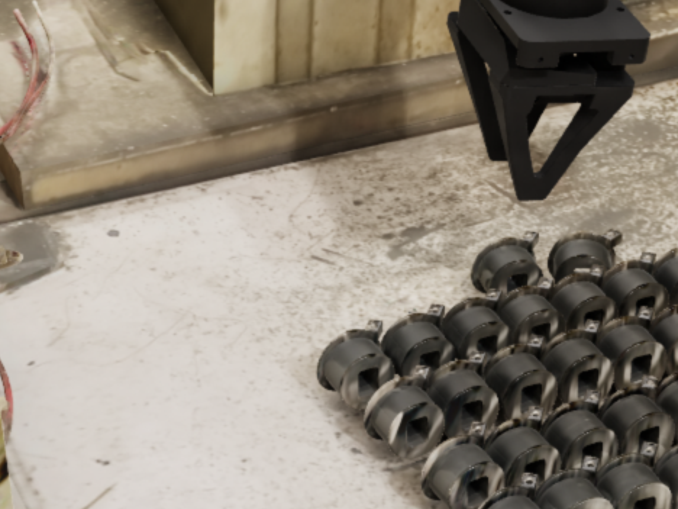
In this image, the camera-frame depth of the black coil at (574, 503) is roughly 957 mm.
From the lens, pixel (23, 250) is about 1184 mm away.
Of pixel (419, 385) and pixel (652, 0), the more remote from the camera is pixel (652, 0).
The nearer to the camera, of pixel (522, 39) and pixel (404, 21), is pixel (522, 39).
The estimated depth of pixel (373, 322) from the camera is 1075 mm.
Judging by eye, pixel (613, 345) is 1064 mm from the camera.
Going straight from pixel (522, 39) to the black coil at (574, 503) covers 210 mm.
